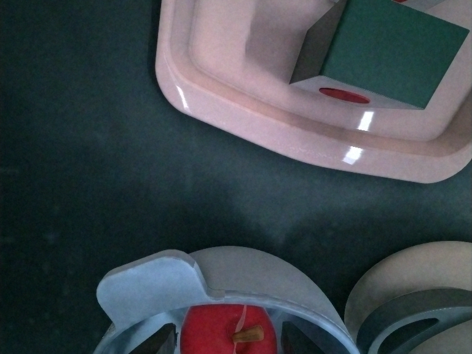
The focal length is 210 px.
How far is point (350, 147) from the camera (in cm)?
9.3
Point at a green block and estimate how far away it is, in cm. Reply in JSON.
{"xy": [373, 72], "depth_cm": 5.9}
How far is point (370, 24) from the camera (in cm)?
5.5
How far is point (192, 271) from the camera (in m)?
0.066
